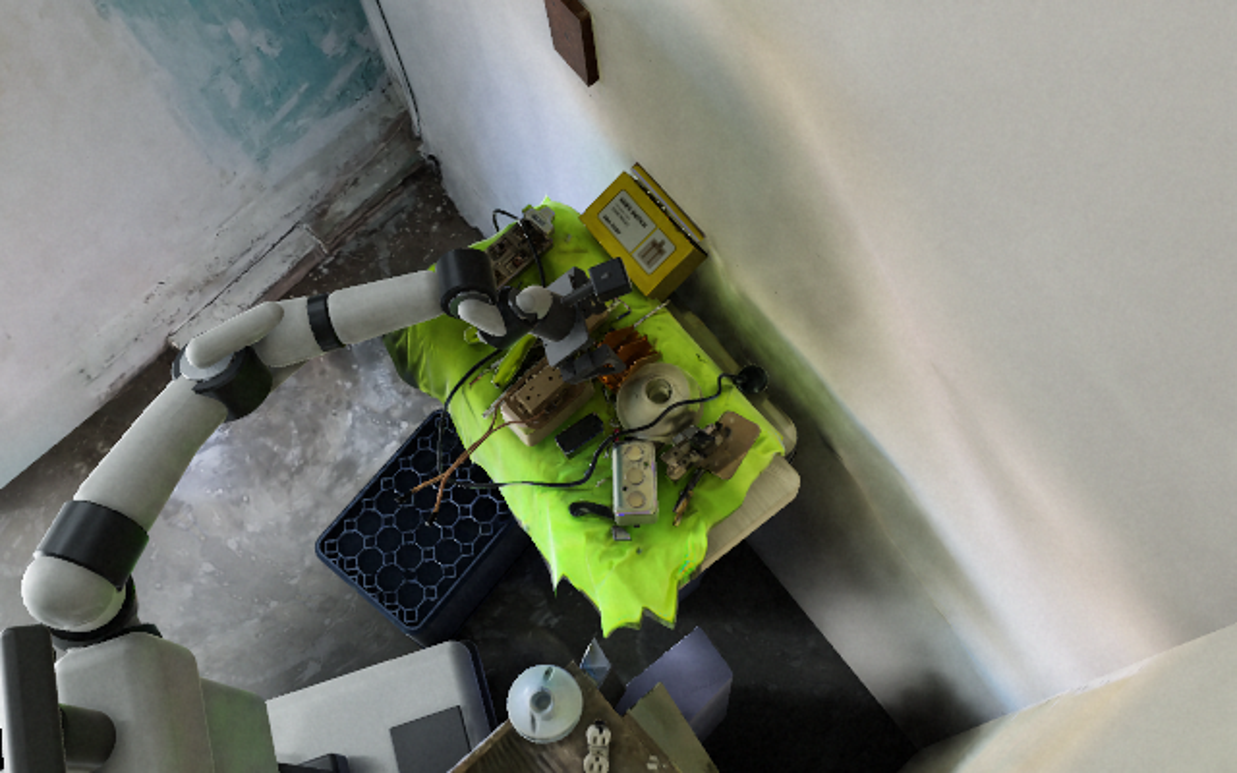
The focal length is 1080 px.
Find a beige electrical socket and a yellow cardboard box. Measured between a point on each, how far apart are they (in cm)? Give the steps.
Beige electrical socket: at (528, 406), depth ≈ 135.5 cm
Yellow cardboard box: at (663, 248), depth ≈ 146.4 cm
Gap in the image plane ≈ 27.6 cm
Depth gap = 146.4 - 135.5 = 10.9 cm
Straight-line distance = √(gap in the image plane² + depth gap²) = √(27.6² + 10.9²) = 29.7 cm
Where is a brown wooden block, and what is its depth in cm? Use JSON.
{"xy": [578, 45], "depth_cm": 135.4}
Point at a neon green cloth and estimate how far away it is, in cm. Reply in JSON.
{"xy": [588, 567], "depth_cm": 136.7}
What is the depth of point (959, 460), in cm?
119.8
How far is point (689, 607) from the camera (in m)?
2.406
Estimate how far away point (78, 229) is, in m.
2.331
